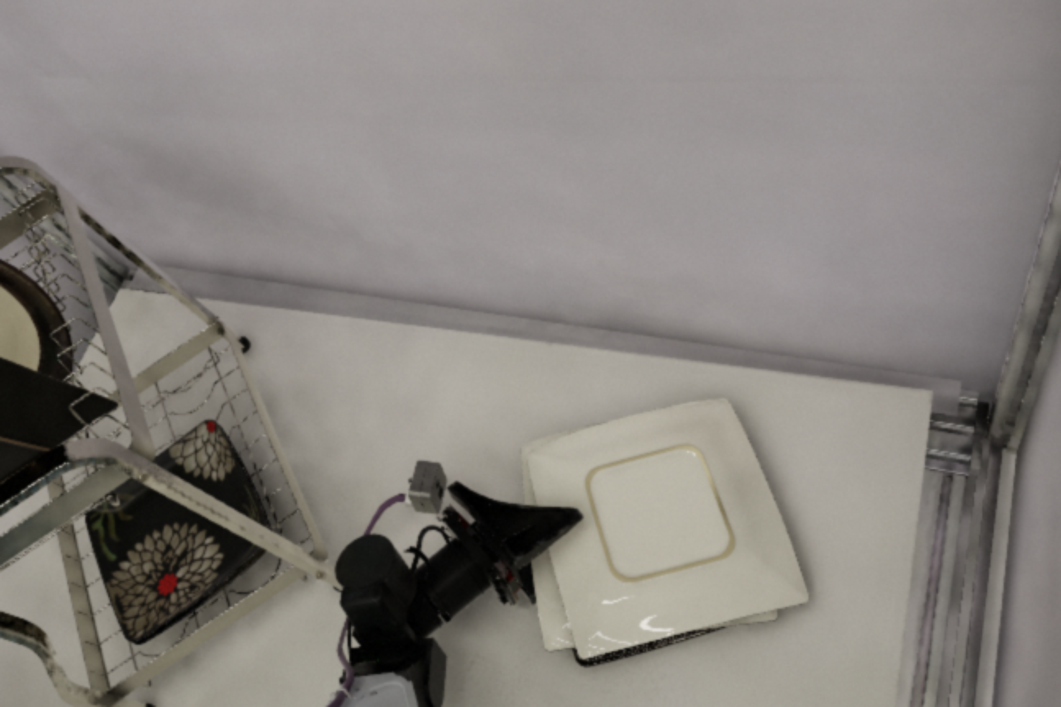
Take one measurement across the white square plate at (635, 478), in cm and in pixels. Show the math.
Actual size ≈ 21.6 cm
Opposite edges: (549, 553), (772, 495)
Apparent size = √((772 - 549)² + (553 - 495)²) = 230 px
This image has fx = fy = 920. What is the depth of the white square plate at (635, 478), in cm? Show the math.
Depth = focal length × actual size / apparent size = 920 × 21.6 / 230 = 86.4 cm
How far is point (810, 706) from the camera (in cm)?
80.2
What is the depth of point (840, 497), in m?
0.88
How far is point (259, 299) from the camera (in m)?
1.28
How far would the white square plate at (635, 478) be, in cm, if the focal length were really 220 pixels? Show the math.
Depth = focal length × actual size / apparent size = 220 × 21.6 / 230 = 20.7 cm
